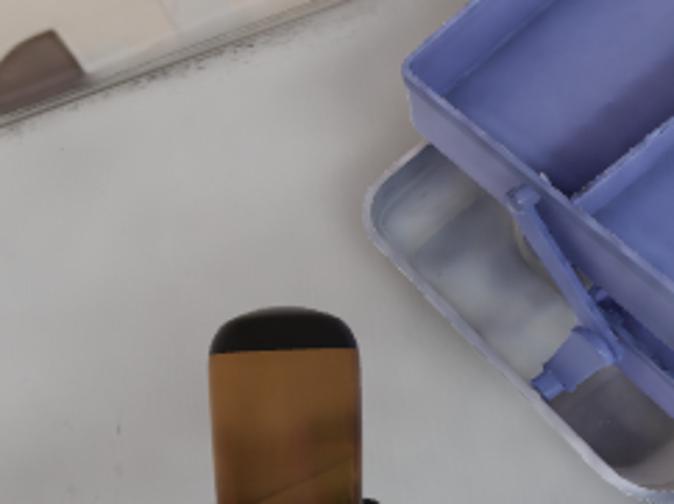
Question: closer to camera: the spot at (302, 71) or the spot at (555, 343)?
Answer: spot at (555, 343)

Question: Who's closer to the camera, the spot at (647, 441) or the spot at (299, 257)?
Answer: spot at (647, 441)

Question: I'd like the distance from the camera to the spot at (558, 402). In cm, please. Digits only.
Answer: 22.8

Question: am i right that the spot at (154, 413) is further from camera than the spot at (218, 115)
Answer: Nope.

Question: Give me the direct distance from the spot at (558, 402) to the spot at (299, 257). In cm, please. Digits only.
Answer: 14.6

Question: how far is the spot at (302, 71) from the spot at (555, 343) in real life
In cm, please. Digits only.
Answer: 21.5

